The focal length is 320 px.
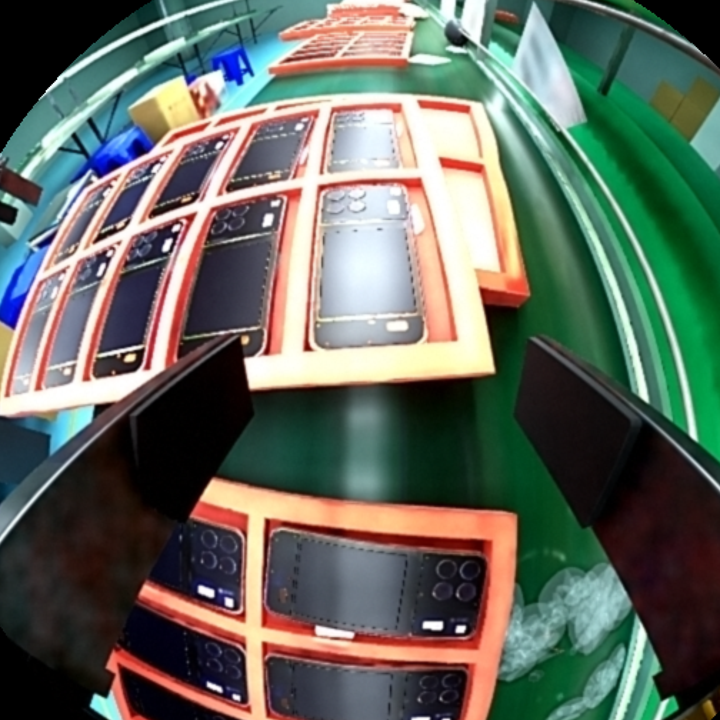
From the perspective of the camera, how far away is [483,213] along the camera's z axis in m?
0.283

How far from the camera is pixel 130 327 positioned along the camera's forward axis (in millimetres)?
222

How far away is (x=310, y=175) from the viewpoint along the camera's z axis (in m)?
0.264

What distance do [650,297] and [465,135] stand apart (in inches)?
12.80

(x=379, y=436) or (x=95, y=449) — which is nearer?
(x=95, y=449)

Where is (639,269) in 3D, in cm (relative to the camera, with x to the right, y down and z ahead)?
(33.8, -12.5, 27.0)

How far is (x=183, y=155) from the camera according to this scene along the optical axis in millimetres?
329

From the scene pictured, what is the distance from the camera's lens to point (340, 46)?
67.9 cm

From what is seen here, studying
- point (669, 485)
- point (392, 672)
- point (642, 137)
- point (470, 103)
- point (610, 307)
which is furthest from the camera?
point (642, 137)

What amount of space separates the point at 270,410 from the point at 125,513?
22.6cm

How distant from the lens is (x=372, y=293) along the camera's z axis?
210 mm

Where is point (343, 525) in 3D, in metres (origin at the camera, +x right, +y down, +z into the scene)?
(-0.014, 0.115, 0.201)

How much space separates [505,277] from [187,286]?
10.35 inches

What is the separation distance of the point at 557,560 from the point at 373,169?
395mm

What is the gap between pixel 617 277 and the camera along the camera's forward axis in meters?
0.284

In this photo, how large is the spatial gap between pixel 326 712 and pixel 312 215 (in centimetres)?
41.5

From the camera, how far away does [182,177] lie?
0.989 feet

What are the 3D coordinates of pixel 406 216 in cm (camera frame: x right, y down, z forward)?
(3.5, -11.7, 23.7)

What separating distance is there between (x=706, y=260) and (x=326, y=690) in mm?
770

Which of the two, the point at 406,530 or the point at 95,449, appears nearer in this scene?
the point at 95,449

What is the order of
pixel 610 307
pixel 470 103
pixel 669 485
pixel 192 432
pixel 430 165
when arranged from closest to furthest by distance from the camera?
pixel 669 485, pixel 192 432, pixel 430 165, pixel 610 307, pixel 470 103

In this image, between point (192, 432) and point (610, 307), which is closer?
point (192, 432)

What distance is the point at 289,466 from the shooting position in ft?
0.805
